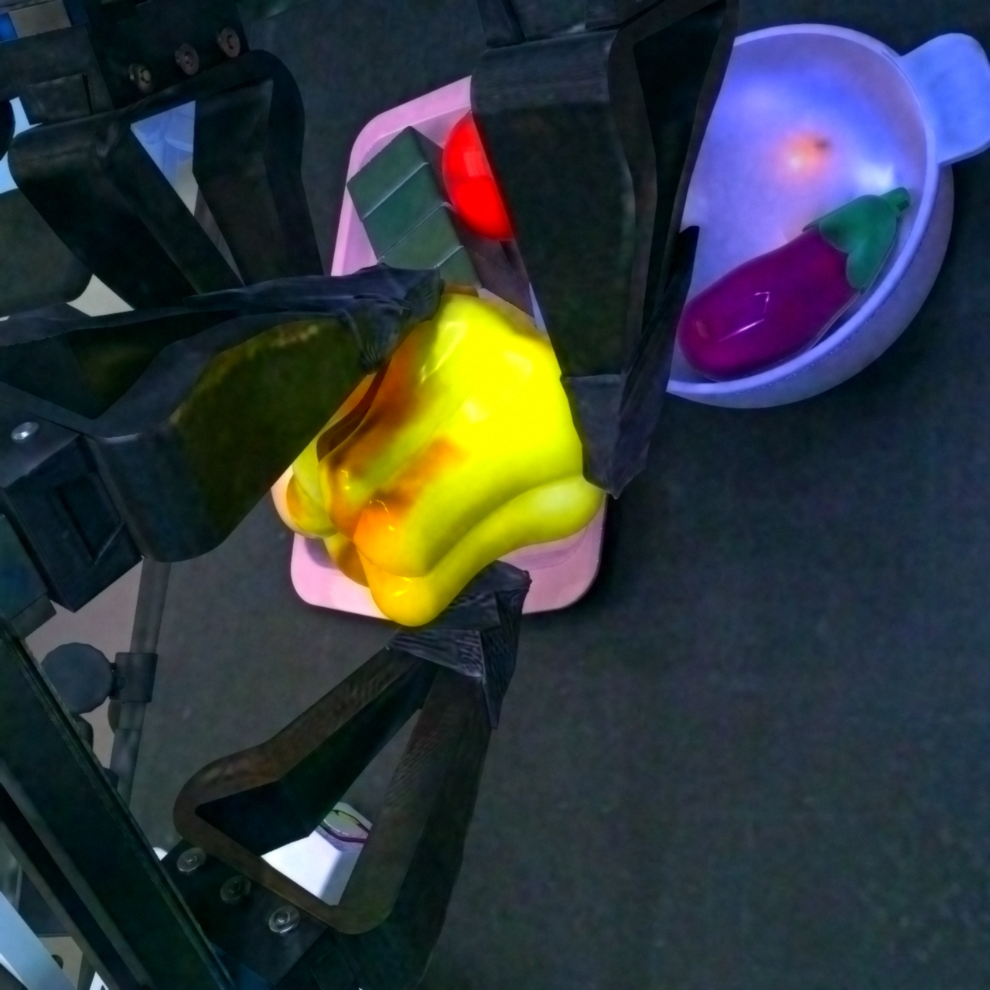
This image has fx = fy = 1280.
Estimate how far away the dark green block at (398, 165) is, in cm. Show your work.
Actual size: about 4.0 cm
Edge pixels: (350, 196), (434, 143)
Apparent size = sqrt((434 - 350)^2 + (196 - 143)^2) = 99 px
Distance from the camera = focal length * actual size / apparent size = 1280 * 4.0 / 99 = 51.7 cm
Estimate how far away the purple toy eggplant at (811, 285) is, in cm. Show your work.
Actual size: about 7.5 cm
Edge pixels: (684, 361), (896, 235)
Apparent size = sqrt((896 - 684)^2 + (361 - 235)^2) = 247 px
Distance from the camera = focal length * actual size / apparent size = 1280 * 7.5 / 247 = 38.9 cm
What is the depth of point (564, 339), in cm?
19.2
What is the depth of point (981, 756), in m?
0.362
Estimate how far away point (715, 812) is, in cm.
40.6
